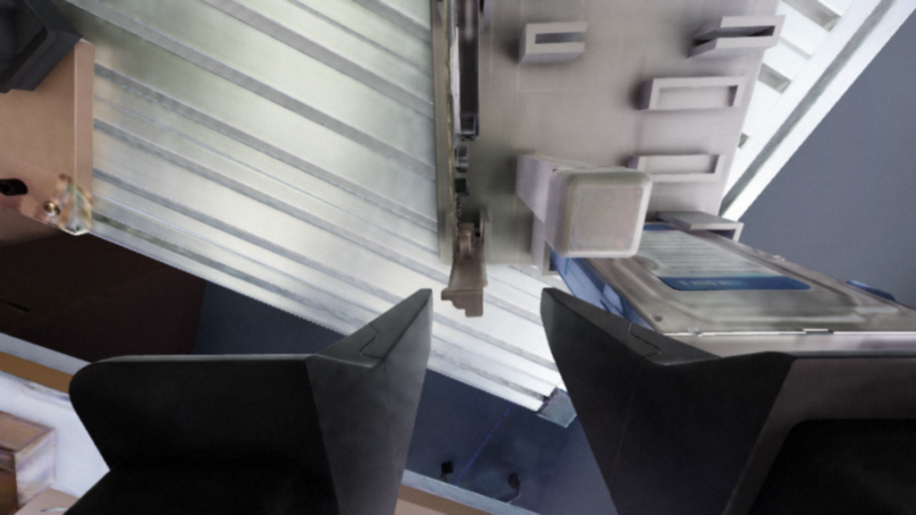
left or right of the gripper, the point at <210, 56>? Tell me briefly. Answer: Easy: left.
Along the tool's pointing axis, how far past the tip is the graphics card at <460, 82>? Tell me briefly. Answer: Something like 6.4 cm.
Measured only along the gripper's pointing direction, how far away from the fingertips is the point at <210, 56>? Tell me briefly. Answer: 15.7 cm ahead.
Which side would I find the point at <800, 24> on relative to my fingers, left or right? Tell me briefly. Answer: Easy: right.
Forward distance along the approach axis, fingertips to the point at <800, 24>? Tell me briefly. Answer: Roughly 14.4 cm ahead of the tips.
sideways and vertical correction to aim the gripper at the graphics card? Tell me briefly. Answer: Move 0.9 cm left and 8.1 cm up.
What distance along the pointing axis separates the jaws from the point at <32, 172>? Tell me briefly. Answer: Around 15.1 cm to go.
